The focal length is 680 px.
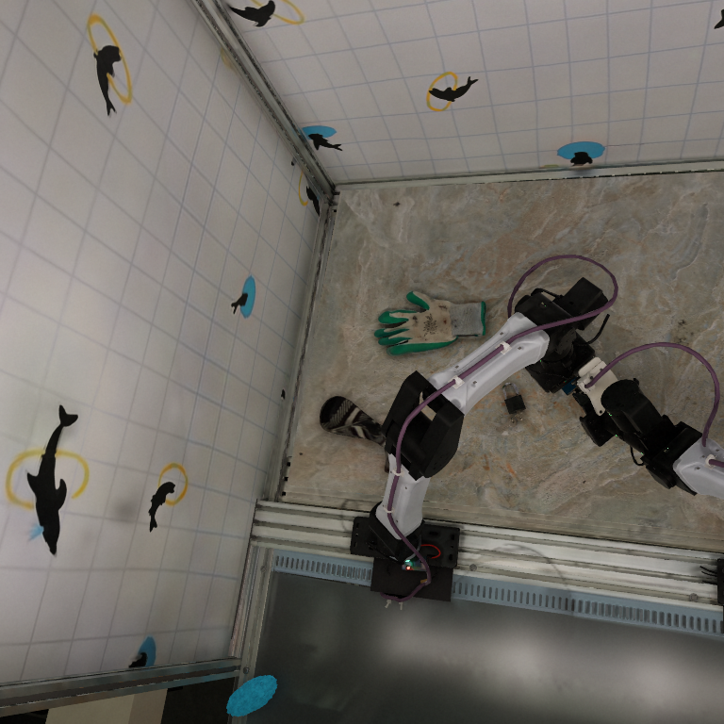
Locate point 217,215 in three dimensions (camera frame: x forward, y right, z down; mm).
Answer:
(1202, -255, -258)

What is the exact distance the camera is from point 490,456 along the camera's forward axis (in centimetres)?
125.5

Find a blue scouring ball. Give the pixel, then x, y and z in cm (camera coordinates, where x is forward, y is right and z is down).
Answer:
[265, 689], at (120.8, -17.1, 57.9)

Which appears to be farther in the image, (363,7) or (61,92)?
(363,7)

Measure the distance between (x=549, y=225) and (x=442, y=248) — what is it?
0.218 metres

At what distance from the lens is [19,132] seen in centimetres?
79.9

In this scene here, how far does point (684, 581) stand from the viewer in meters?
1.093

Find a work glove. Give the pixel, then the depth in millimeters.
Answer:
(441, 313), 1360 millimeters

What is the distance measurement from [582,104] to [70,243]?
91.8cm

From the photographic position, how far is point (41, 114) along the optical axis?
82.9 centimetres

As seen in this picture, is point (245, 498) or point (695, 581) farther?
point (245, 498)

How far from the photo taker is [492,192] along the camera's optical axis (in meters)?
1.436

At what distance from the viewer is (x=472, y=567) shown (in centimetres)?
119.5

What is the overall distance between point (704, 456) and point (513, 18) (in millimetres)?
729

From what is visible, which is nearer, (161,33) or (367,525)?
(161,33)

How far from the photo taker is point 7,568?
803mm

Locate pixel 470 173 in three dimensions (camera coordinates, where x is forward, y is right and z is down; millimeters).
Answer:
(1500, 239, -413)

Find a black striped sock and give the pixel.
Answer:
(352,419)

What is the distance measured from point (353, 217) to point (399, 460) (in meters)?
0.759

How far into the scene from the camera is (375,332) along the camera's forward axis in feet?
4.566
